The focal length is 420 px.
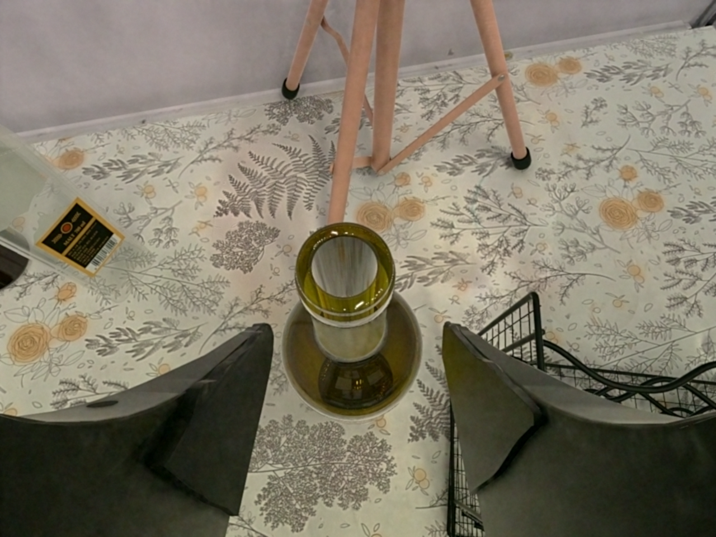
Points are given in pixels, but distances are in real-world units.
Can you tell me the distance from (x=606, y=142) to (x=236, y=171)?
427 mm

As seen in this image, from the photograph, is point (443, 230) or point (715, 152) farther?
point (715, 152)

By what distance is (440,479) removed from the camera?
14.05 inches

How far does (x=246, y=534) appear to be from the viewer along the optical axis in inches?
13.50

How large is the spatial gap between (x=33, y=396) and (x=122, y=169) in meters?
0.250

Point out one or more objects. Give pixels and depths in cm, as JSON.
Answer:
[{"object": "olive green wine bottle", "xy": [356, 343], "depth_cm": 14.8}, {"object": "clear glass bottle", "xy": [92, 243], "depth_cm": 34.1}, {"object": "black wire wine rack", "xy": [623, 386], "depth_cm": 19.6}]

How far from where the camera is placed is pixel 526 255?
1.420 ft

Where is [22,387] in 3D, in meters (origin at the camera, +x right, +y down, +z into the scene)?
(-0.311, 0.111, 0.387)

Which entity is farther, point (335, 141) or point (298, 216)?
point (335, 141)

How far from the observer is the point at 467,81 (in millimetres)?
519

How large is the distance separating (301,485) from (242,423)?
0.282 meters

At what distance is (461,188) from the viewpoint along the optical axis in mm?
463

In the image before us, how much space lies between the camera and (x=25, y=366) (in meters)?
0.394

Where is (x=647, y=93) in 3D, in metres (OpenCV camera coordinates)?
(0.354, -0.215, 0.511)

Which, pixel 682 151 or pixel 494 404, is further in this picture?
pixel 682 151

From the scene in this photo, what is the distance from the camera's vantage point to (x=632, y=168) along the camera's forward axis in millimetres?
471

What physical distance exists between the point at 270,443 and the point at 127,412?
1.099 feet

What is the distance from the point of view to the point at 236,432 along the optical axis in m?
0.108
